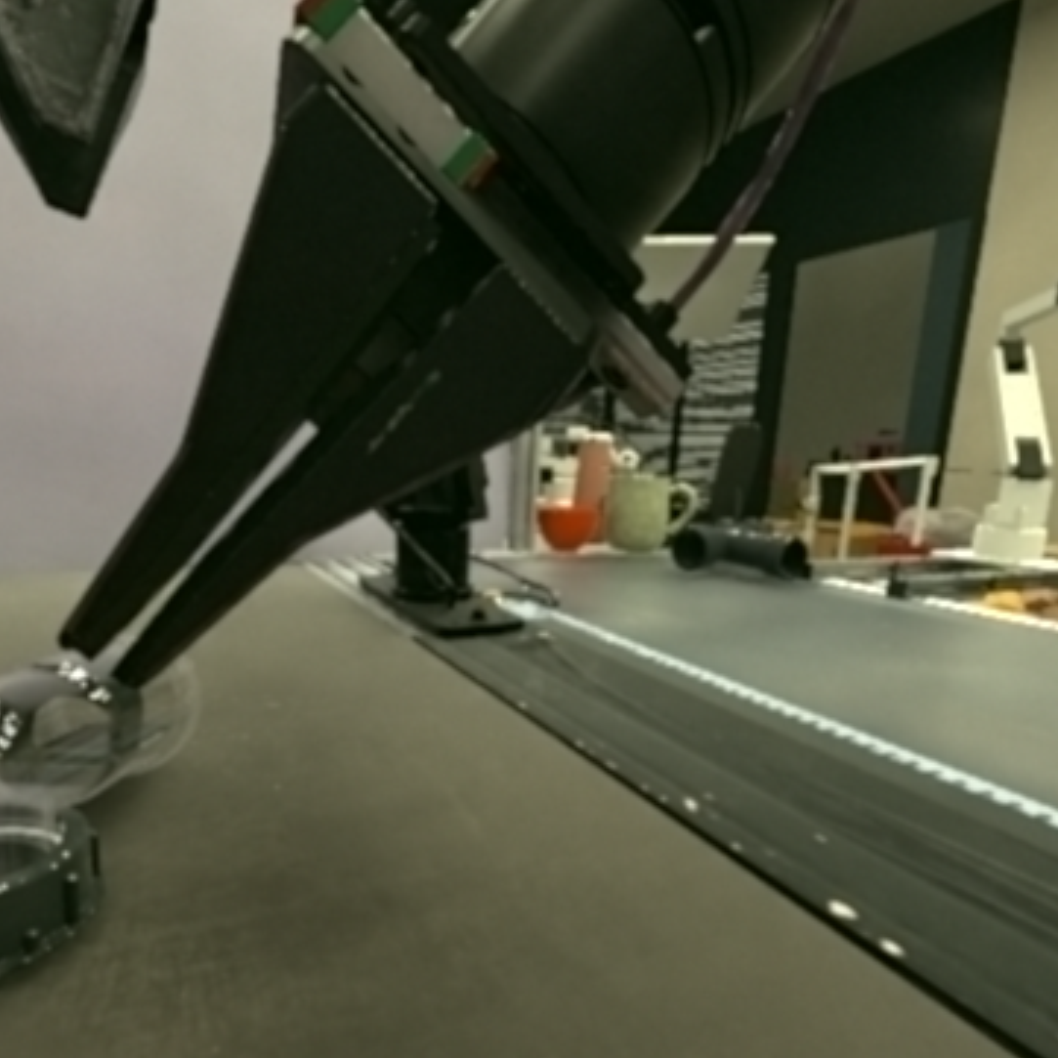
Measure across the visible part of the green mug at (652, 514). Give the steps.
True span ≈ 12.0 cm
Edge pixels: (603, 514), (690, 514)
Span in pixels = 690 - 603 = 87 px
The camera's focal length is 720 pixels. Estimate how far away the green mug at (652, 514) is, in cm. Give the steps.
Distance from the camera = focal length × true span / span in pixels = 720 × 12.0 / 87 = 99.3 cm
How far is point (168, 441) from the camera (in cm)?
78.4
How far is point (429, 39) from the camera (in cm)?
9.9
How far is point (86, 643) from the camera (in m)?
0.09
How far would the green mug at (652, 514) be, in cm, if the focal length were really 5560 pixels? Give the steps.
Distance from the camera = focal length × true span / span in pixels = 5560 × 12.0 / 87 = 766.9 cm
